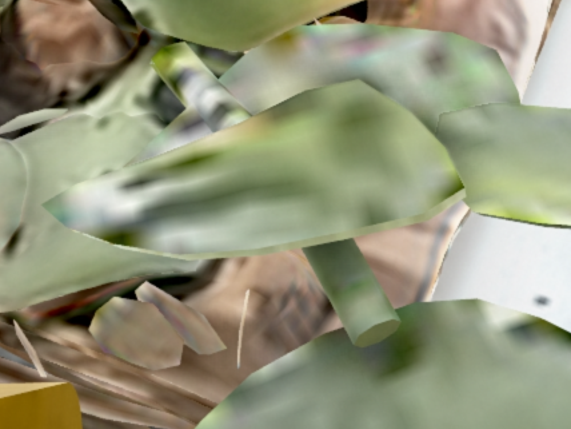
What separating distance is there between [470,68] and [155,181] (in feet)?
0.124

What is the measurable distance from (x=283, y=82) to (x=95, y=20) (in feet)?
0.256

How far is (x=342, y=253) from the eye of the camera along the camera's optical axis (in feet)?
0.281

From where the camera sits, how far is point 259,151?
0.083 m

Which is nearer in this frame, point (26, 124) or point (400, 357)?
point (400, 357)

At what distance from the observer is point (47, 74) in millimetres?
173

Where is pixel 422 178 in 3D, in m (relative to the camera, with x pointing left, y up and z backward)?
(-0.011, 0.003, -0.081)

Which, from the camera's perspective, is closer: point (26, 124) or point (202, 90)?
point (202, 90)

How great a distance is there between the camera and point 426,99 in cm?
10.1

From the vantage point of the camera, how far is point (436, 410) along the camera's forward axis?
0.085m

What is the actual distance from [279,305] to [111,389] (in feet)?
0.123

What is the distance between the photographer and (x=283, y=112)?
0.084 meters

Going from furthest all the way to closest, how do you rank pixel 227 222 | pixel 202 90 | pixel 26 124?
pixel 26 124
pixel 202 90
pixel 227 222

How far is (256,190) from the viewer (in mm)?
81

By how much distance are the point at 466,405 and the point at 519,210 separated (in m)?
0.018

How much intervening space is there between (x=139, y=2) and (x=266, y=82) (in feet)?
0.238

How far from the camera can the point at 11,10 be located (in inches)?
7.06

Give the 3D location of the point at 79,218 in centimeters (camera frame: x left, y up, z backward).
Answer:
(1.7, 0.0, -8.4)

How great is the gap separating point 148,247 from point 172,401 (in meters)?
0.076

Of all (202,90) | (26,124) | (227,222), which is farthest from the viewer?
(26,124)

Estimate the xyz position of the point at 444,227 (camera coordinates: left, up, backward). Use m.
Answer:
(-0.027, -0.002, -0.167)

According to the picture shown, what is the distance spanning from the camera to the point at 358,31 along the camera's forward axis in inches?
4.18

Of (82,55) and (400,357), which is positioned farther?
(82,55)
